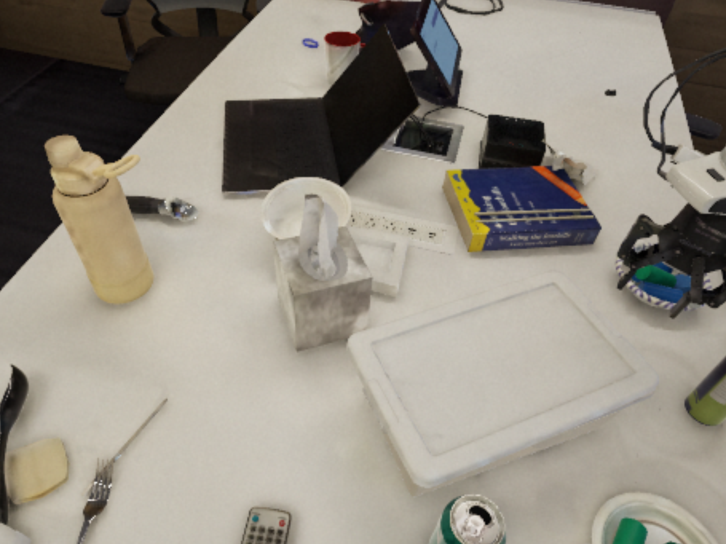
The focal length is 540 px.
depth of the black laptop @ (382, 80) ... 1.092 meters.
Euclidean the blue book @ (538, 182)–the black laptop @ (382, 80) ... 0.370 meters.
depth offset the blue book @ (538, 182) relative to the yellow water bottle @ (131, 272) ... 0.240 meters.
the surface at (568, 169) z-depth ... 1.090 meters.
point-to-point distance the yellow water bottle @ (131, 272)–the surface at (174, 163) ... 0.364 meters.
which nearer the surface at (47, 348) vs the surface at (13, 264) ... The surface at (47, 348).
